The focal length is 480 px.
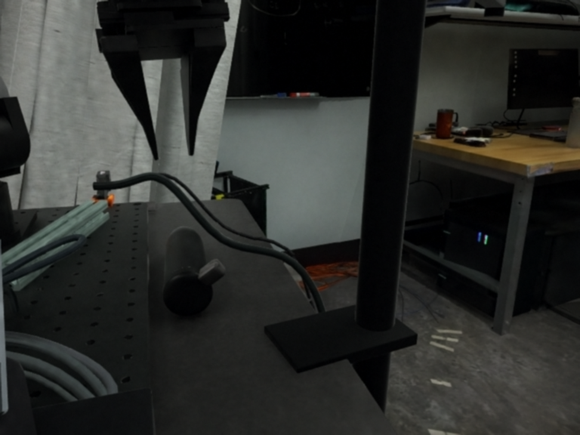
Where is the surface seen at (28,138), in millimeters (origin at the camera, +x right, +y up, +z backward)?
(-259, 78, -473)

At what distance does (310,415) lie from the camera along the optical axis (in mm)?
289

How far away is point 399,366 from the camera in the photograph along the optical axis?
193.0 cm

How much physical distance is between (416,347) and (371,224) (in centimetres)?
186.6

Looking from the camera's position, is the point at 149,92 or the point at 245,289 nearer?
the point at 245,289

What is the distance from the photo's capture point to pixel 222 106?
1.111 metres

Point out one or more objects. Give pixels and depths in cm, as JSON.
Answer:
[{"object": "black cylinder", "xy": [183, 290], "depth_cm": 39.0}]

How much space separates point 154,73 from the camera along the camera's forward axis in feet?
3.054

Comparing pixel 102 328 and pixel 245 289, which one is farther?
pixel 245 289

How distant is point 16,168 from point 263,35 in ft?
6.231

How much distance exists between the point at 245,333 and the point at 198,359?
4.7 centimetres

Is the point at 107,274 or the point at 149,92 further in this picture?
the point at 149,92

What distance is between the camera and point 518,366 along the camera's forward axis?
1944 mm

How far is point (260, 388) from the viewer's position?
1.028ft

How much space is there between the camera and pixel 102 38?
0.933 ft

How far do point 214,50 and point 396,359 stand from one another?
1.872 meters

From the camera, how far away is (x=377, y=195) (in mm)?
340

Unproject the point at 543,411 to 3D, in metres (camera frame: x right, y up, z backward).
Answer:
(0.901, -0.689, -1.699)
